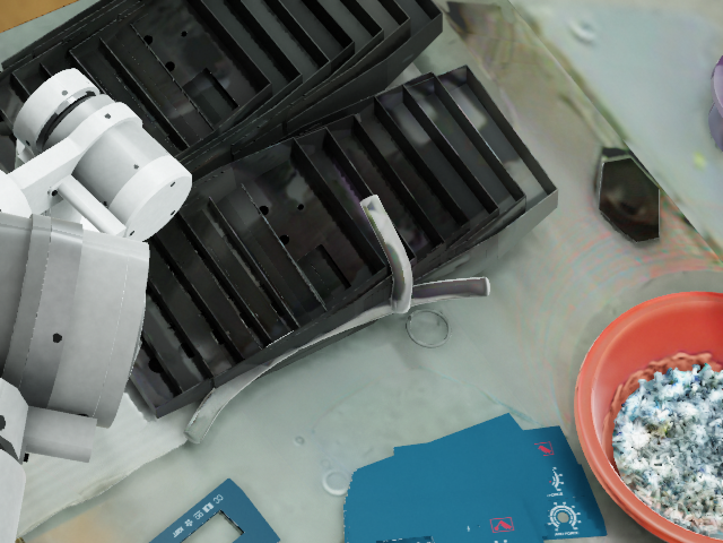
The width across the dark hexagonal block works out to 0.05 meters.
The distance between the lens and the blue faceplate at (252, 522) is 2.05 meters.
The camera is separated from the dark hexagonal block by 2.27 meters.
